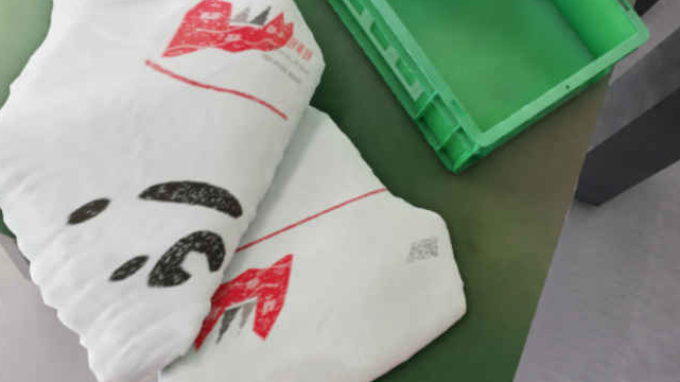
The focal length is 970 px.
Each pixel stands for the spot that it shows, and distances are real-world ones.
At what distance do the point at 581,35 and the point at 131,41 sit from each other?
0.613 metres

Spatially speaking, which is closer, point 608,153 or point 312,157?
point 312,157

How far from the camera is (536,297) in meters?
1.244

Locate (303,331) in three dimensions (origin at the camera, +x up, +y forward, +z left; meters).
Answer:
(-0.164, 1.144, 0.042)

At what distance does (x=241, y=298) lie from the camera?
114.0cm

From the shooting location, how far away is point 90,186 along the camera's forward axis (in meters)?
1.119

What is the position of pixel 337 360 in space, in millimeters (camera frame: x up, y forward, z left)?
(-199, 1152, 2)

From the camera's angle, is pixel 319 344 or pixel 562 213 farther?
pixel 562 213

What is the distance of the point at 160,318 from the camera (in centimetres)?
110.4

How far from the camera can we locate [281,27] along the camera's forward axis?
3.881ft

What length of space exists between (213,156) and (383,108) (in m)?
0.257

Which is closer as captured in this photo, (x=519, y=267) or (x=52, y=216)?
(x=52, y=216)

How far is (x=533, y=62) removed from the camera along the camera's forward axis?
1327mm

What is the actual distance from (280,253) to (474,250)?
0.847 ft

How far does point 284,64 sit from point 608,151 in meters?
0.936

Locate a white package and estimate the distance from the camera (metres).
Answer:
(197,82), 1.143 metres

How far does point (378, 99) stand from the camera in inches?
50.26

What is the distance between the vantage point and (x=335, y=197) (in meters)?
1.187
